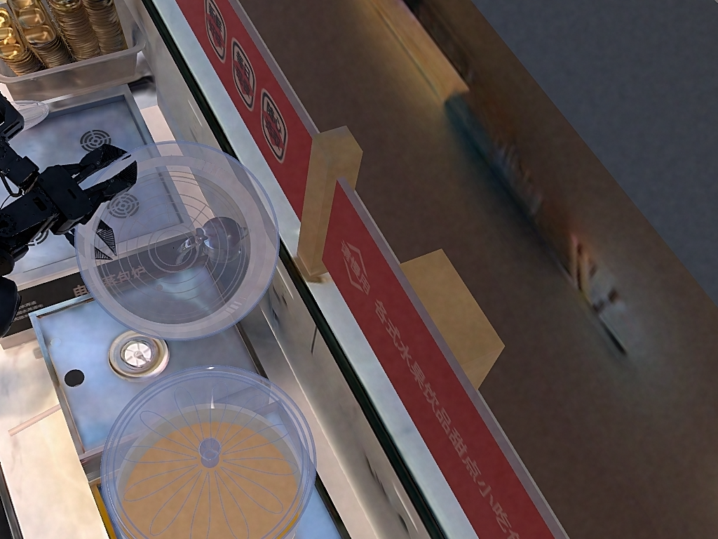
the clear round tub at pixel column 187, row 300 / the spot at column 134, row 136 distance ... 66 centimeters
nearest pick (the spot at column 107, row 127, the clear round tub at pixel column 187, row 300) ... The clear round tub at pixel column 187, row 300
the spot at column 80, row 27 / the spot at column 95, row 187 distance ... 96 centimeters
